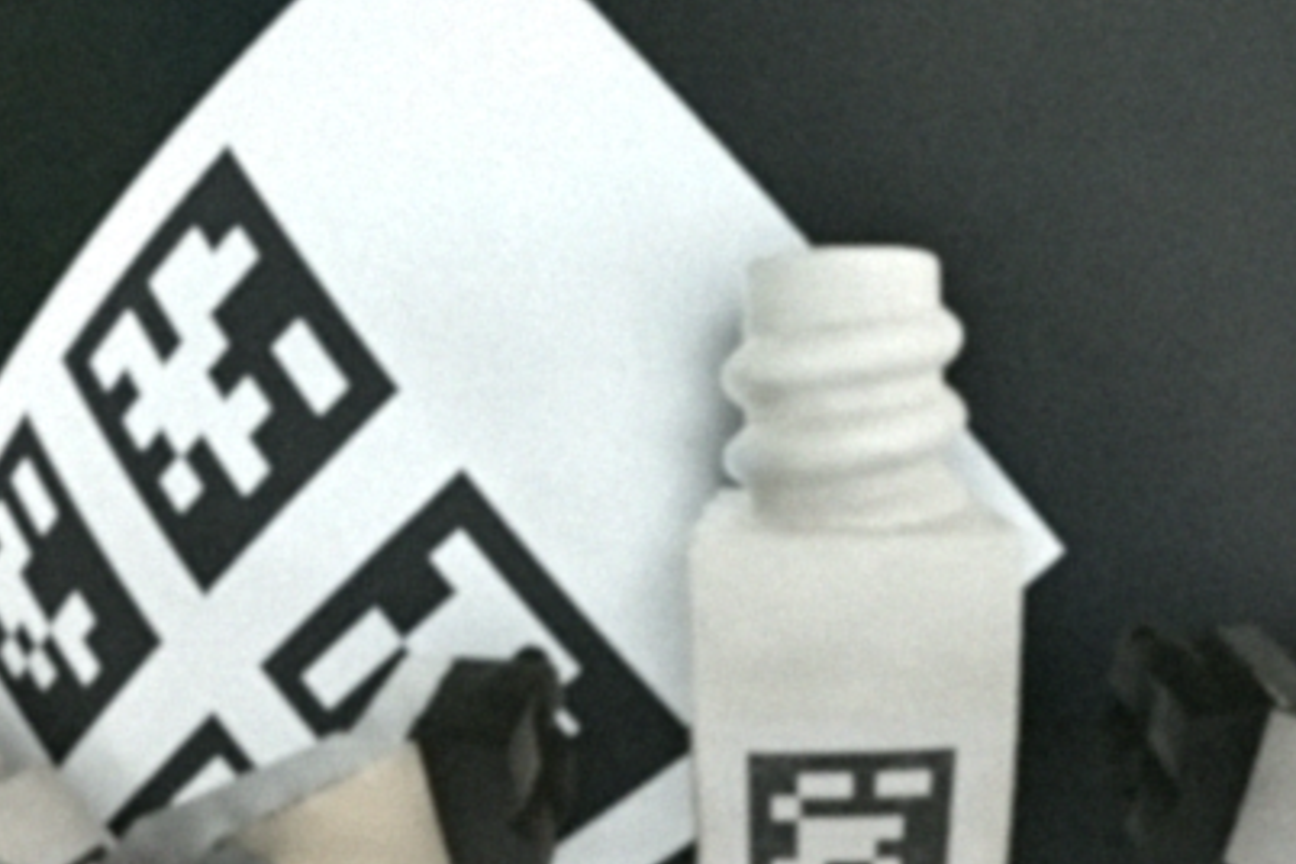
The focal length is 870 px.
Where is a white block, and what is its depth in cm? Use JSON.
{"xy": [849, 820], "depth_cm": 7.4}
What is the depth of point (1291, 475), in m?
0.101
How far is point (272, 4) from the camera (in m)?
0.107
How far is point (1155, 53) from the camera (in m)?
0.101
